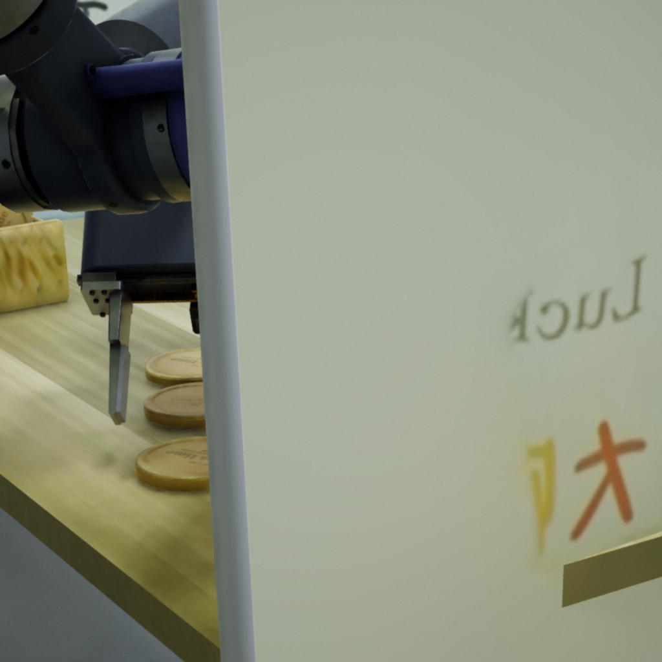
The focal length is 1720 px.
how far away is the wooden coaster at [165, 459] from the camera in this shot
43.0 inches.
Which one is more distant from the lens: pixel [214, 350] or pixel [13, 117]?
Pixel [13, 117].
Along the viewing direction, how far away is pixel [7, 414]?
47.8 inches.
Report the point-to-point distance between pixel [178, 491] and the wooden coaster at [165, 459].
1.4 inches.
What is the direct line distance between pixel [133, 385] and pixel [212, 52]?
24.0 inches.
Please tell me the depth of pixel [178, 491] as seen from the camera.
41.8 inches.
